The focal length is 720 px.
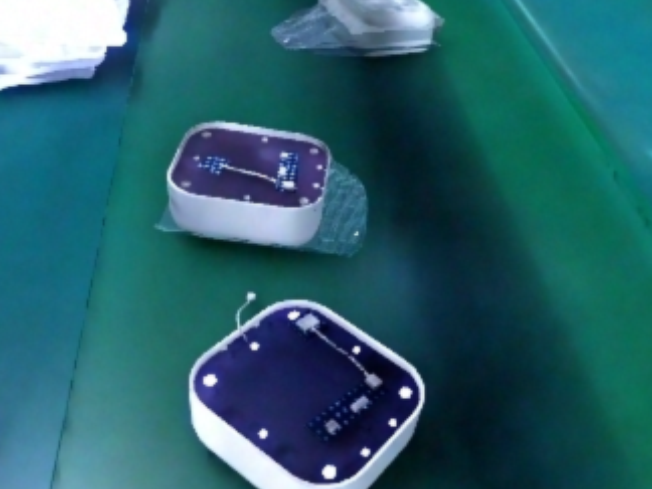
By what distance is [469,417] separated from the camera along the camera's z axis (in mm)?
408

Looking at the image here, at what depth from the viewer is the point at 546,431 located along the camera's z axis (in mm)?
405

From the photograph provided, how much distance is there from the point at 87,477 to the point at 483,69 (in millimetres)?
557

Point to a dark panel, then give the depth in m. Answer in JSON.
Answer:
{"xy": [276, 379], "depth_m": 0.371}

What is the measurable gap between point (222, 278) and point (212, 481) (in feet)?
0.47

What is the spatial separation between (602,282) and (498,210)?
0.10m

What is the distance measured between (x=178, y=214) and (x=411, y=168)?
0.20 metres

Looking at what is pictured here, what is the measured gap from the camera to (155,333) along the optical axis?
436 mm

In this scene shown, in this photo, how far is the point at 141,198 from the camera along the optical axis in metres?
0.53

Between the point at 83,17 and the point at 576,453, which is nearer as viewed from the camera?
the point at 576,453

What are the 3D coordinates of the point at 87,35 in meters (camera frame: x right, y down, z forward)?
(-0.183, -0.164, 0.593)

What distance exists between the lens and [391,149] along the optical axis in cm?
60.9

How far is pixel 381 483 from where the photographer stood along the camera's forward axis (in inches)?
14.69

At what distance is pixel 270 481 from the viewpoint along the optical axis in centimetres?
34.2

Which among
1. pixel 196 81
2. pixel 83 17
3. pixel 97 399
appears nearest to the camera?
pixel 97 399

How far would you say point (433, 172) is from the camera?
59.1cm

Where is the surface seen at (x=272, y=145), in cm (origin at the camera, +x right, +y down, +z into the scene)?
(-3.7, -7.1, 52.8)

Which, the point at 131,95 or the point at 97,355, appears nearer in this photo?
the point at 97,355
